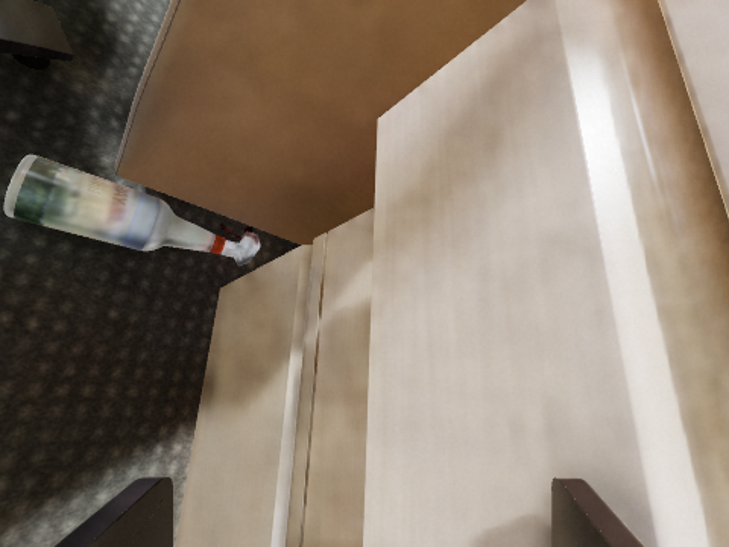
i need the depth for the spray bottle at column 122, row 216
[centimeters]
about 49.8 centimetres
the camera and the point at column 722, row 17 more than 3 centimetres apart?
yes
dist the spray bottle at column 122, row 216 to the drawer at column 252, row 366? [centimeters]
about 29.7 centimetres
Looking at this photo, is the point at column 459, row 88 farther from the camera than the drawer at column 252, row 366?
no
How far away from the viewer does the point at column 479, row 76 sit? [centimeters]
about 13.0 centimetres
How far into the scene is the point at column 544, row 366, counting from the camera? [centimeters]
about 8.7 centimetres
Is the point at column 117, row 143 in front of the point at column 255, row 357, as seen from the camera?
no
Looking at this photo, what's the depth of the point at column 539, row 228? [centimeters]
about 9.6 centimetres
